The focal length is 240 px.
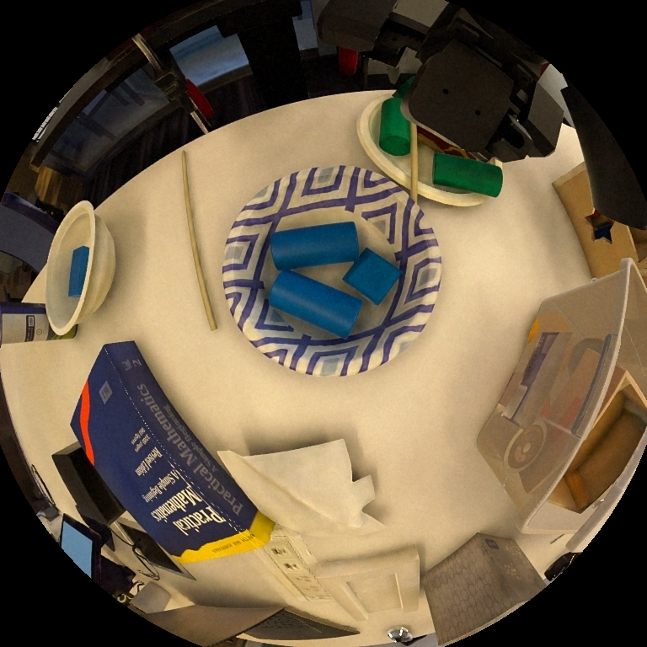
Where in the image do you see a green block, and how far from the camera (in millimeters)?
[469, 168], 136 millimeters

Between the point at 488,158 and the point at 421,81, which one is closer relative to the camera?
the point at 421,81

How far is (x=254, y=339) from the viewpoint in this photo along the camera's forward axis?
0.150 meters

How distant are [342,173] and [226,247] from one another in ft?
0.317

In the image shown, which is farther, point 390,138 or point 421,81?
point 390,138

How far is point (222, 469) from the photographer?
0.624 feet

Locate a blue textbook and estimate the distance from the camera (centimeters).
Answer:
(114, 436), 15.8 centimeters

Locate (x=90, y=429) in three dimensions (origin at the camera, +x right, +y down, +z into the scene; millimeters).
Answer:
(-271, 123, 161)

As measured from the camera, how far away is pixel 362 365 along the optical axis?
0.474ft

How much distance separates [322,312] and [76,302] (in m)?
0.329

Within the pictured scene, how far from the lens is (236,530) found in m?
0.147

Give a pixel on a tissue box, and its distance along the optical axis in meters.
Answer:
[476, 542], 0.160 meters

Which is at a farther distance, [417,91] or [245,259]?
[245,259]

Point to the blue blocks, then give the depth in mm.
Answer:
(342,235), 151 mm

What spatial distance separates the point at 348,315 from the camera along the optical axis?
15.0 centimetres

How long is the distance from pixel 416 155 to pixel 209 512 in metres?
0.355

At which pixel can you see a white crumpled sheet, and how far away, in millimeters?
(314, 481), 152 millimeters

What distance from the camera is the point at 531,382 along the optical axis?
0.448ft

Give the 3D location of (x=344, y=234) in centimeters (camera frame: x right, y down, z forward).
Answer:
(1.4, -5.9, 15.1)

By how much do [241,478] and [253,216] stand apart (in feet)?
0.696

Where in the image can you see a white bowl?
(103, 258)

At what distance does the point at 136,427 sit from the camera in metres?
0.153

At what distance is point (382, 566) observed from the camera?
0.529 ft
